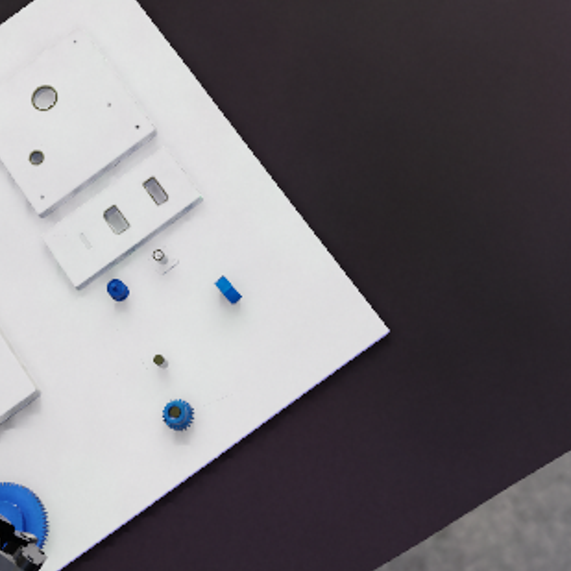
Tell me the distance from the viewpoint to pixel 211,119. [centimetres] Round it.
102 centimetres
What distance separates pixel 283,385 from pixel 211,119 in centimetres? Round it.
21 centimetres
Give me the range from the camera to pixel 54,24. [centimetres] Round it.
105 centimetres
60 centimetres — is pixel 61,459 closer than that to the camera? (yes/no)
No
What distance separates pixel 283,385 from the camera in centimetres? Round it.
97 centimetres
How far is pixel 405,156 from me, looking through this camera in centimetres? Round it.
100 centimetres
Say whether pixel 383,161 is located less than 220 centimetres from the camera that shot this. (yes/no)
Yes
